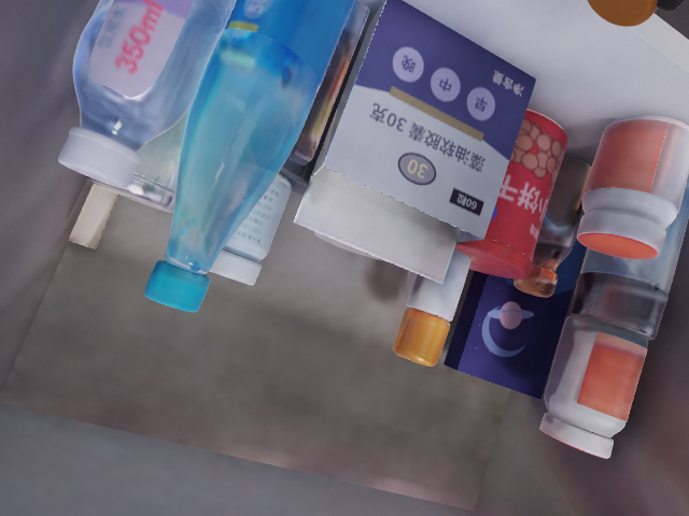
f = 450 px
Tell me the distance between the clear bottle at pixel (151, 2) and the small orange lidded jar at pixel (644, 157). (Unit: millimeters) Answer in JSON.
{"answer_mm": 305}
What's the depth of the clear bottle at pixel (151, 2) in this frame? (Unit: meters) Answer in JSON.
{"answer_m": 0.20}
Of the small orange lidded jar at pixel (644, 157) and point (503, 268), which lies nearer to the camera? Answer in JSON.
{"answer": "small orange lidded jar at pixel (644, 157)"}
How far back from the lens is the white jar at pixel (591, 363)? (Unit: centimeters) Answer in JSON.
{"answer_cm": 34}
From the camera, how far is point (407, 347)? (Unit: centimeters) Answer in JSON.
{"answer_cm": 35}
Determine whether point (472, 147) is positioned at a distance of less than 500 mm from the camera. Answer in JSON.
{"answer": true}
